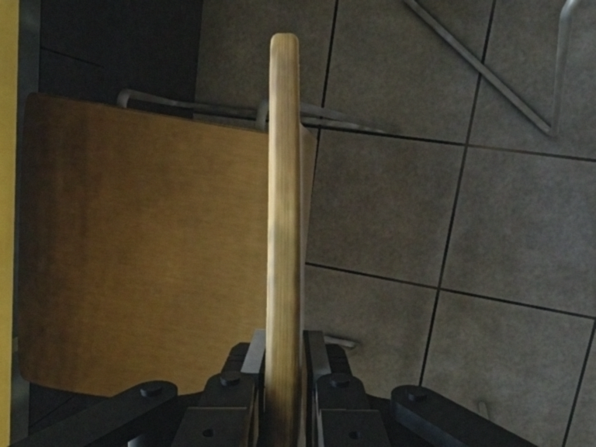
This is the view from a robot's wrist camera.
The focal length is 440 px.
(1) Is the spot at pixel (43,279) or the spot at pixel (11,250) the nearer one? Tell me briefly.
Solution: The spot at pixel (11,250) is nearer the lens.
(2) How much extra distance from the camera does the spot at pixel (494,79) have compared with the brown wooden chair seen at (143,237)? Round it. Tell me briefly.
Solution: By about 27 cm.
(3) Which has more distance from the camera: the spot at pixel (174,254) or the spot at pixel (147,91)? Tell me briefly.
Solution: The farther one is the spot at pixel (147,91).
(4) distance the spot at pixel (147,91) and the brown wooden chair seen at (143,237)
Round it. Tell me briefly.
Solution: My estimate is 58 cm.
